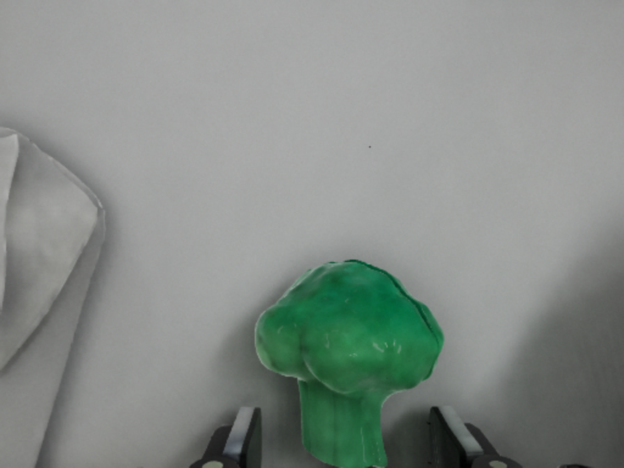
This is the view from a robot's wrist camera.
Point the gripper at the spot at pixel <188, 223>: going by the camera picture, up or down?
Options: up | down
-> up
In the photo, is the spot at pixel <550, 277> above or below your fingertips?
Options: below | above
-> above
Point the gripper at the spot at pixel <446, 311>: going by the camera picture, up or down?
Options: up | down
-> up
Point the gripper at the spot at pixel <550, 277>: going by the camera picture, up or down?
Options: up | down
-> up
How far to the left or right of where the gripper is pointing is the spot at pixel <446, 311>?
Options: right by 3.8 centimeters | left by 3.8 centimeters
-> right by 3.8 centimeters
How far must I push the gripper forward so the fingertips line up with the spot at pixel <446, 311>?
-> 1.1 centimeters
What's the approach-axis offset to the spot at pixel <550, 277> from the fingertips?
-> 1.4 centimeters
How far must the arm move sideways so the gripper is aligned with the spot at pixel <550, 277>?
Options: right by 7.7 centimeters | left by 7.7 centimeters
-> right by 7.7 centimeters
